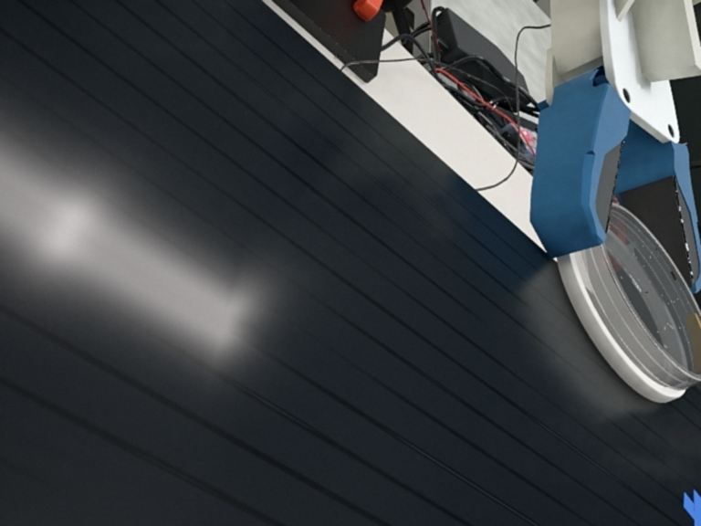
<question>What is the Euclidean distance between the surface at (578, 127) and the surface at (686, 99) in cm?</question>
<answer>121.3 cm</answer>
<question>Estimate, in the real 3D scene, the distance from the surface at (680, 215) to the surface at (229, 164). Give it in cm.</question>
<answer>25.9 cm</answer>
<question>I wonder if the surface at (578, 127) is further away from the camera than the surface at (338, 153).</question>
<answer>Yes</answer>
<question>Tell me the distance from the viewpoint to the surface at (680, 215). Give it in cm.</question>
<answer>37.6 cm</answer>
